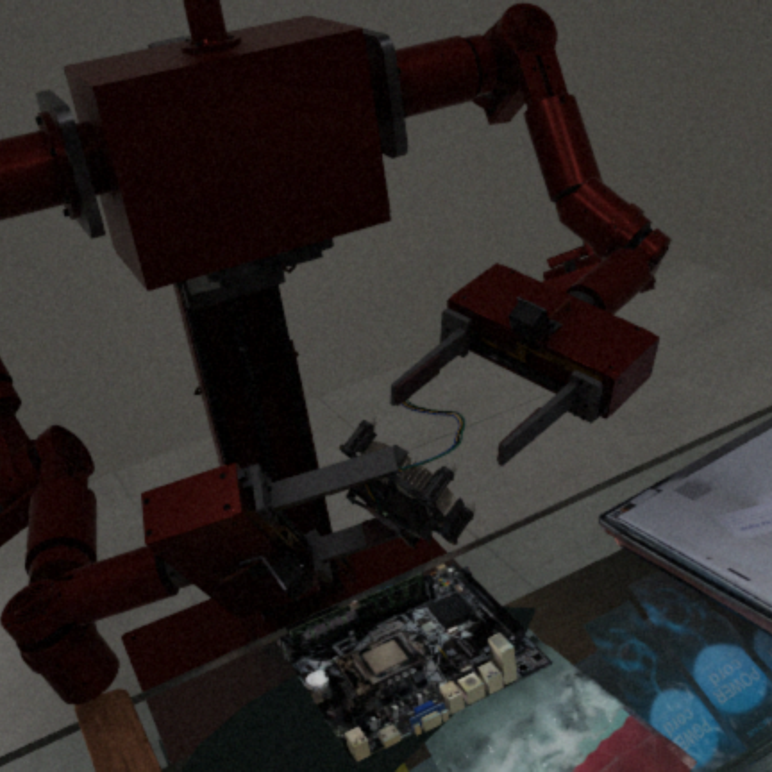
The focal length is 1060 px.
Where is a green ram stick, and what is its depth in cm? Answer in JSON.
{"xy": [320, 633], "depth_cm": 93.1}
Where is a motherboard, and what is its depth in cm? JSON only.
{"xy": [474, 644], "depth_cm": 91.9}
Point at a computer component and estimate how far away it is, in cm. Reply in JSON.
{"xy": [417, 660], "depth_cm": 90.1}
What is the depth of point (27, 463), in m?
1.042
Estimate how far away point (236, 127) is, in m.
1.156
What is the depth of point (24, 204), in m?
1.131
